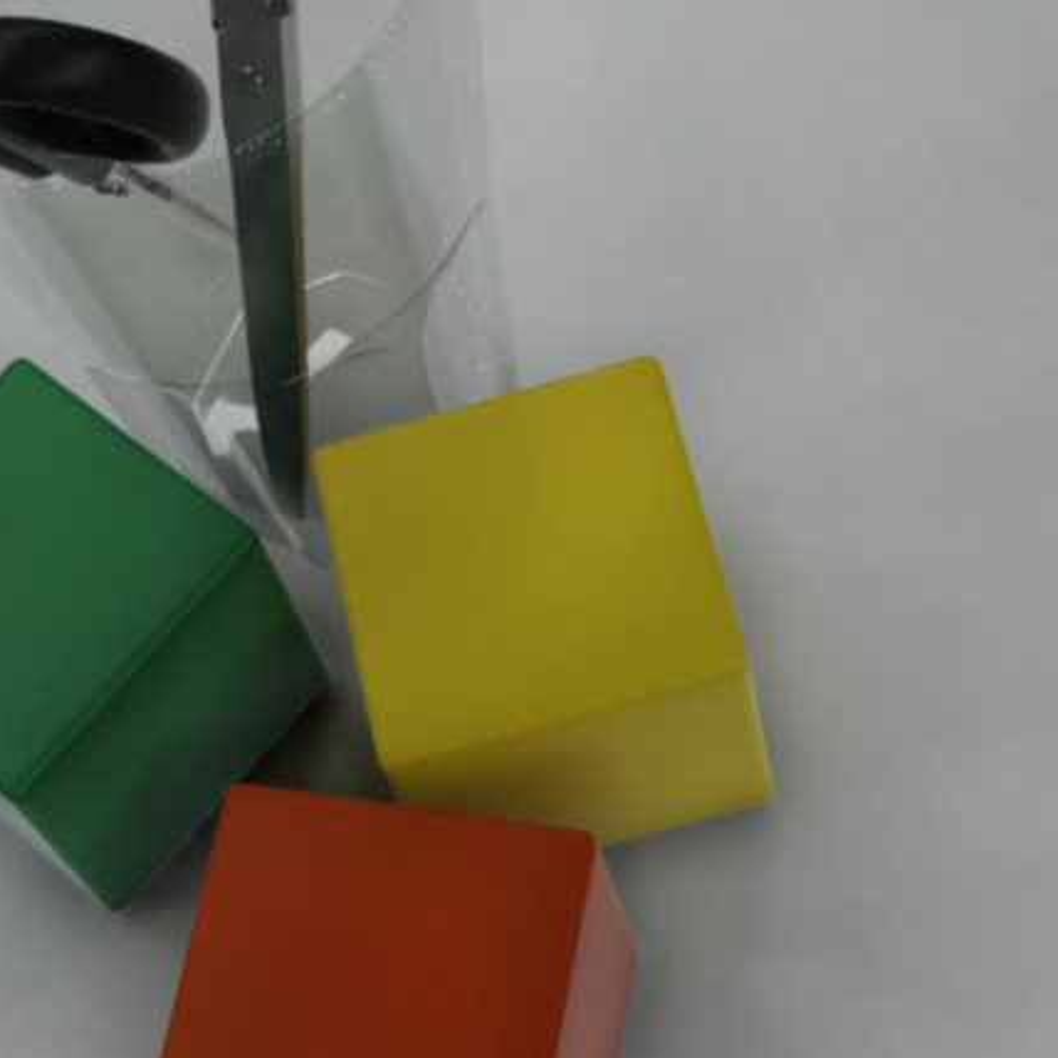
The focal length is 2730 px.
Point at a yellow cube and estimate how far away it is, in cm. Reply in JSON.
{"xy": [594, 589], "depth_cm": 35.7}
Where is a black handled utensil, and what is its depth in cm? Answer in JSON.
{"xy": [80, 127], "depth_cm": 31.4}
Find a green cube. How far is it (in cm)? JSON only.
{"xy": [30, 681], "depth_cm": 36.7}
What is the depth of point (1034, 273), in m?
0.421
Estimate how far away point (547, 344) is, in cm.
43.2
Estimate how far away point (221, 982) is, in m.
0.344
